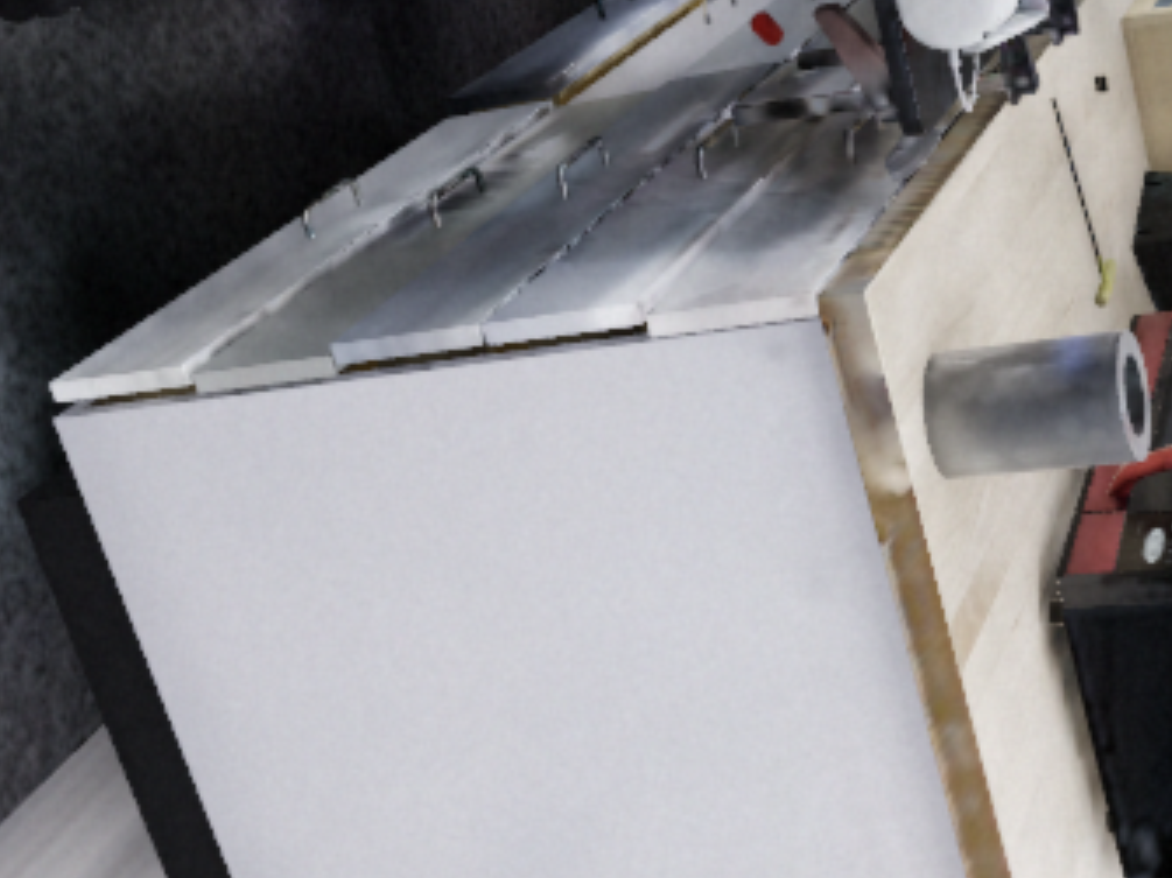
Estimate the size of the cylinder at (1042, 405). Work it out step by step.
True size ≈ 17.7 cm
Opposite edges: (923, 420), (1147, 393)
Apparent size = √((1147 - 923)² + (420 - 393)²) = 226 px
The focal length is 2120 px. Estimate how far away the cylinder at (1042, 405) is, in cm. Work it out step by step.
Depth = focal length · true size / apparent size = 2120 · 17.7 / 226 = 166.0 cm
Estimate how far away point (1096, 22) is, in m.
2.334
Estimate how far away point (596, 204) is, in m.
1.947
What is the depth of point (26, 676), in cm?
190.9
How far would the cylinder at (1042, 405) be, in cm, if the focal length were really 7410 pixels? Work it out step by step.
Depth = focal length · true size / apparent size = 7410 · 17.7 / 226 = 580.3 cm
